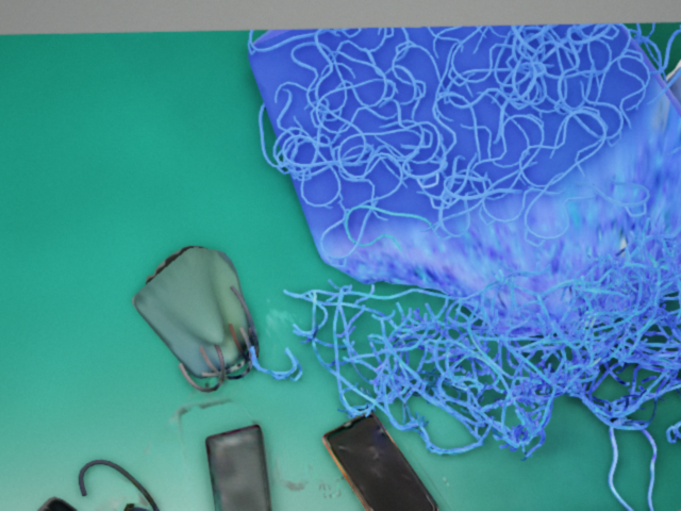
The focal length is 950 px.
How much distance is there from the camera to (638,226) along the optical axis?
1.260 m

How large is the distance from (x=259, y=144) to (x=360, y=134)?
188 mm

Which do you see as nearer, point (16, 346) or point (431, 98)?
point (16, 346)

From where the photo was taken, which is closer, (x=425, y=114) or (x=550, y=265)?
(x=550, y=265)

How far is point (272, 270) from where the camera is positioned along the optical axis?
133.9cm

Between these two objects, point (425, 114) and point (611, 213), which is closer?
point (611, 213)

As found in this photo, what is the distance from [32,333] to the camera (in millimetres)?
1260

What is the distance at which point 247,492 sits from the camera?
3.871ft

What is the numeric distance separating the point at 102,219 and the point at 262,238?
0.224m

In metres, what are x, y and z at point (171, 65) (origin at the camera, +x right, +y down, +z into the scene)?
(-0.258, -0.291, 1.461)

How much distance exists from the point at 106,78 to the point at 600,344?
2.671ft

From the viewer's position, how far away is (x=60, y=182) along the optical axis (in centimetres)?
135.6

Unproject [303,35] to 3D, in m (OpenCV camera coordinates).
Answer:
(-0.053, -0.319, 1.381)

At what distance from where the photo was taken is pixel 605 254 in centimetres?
120.9

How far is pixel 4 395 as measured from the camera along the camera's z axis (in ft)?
4.010

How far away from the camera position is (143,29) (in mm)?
247

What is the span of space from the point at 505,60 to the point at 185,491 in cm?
72.6
